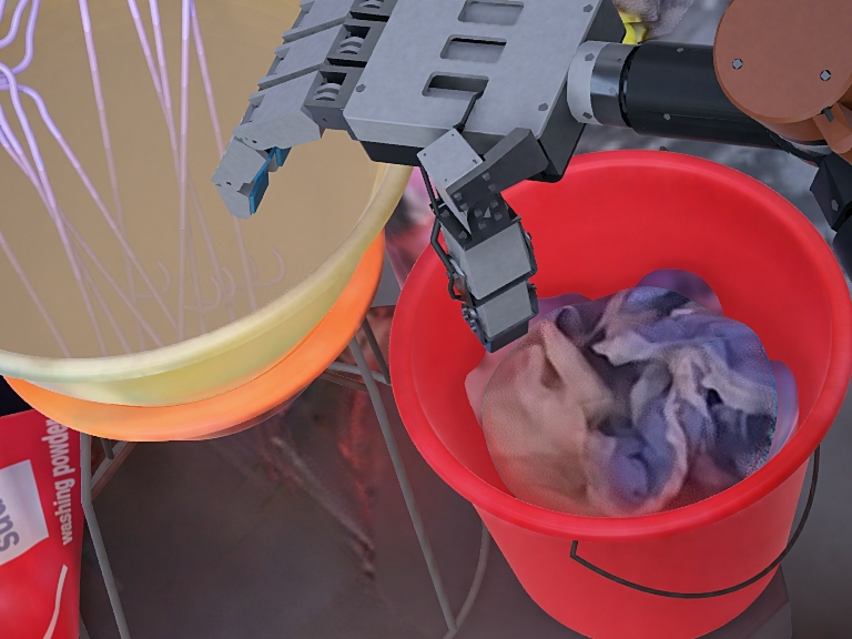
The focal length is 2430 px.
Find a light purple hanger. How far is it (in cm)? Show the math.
Location: (13, 95)
Edge pixels: (3, 63), (43, 168)
Apparent size = sqrt((43 - 3)^2 + (168 - 63)^2) = 112 px
Physical size: about 7.4 cm
Distance from the camera = focal length * physical size / apparent size = 2430 * 7.4 / 112 = 160.6 cm
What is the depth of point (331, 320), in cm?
163.1
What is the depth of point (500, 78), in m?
1.201
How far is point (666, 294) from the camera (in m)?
1.895
